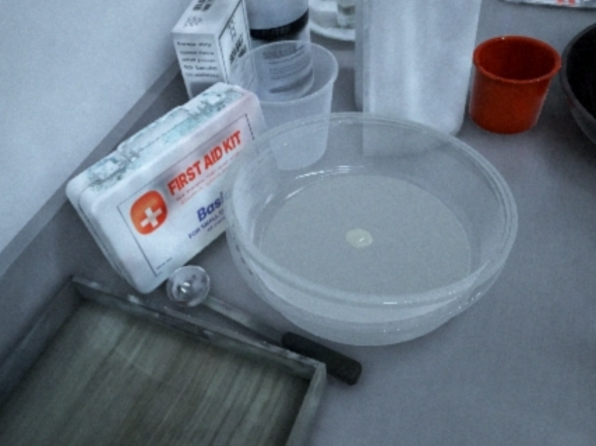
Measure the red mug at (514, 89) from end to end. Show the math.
Physical span ≈ 11.4 cm
Opposite edges: (511, 133), (518, 36)
Apparent span = √((518 − 511)² + (133 − 36)²) = 97 px
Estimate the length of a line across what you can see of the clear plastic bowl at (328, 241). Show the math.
Physical span ≈ 25.0 cm
Opposite edges: (224, 217), (517, 217)
Apparent span = 517 − 224 = 293 px
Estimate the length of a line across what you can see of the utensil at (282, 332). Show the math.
Physical span ≈ 20.5 cm
Opposite edges: (169, 276), (361, 372)
Apparent span = √((361 − 169)² + (372 − 276)²) = 215 px
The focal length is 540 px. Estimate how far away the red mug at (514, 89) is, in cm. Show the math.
Depth = focal length × physical span / apparent span = 540 × 11.4 / 97 = 63.5 cm
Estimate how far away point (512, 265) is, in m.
0.518
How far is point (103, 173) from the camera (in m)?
0.477
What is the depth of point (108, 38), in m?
0.541
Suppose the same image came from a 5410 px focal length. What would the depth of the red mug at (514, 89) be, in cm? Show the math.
Depth = focal length × physical span / apparent span = 5410 × 11.4 / 97 = 635.8 cm
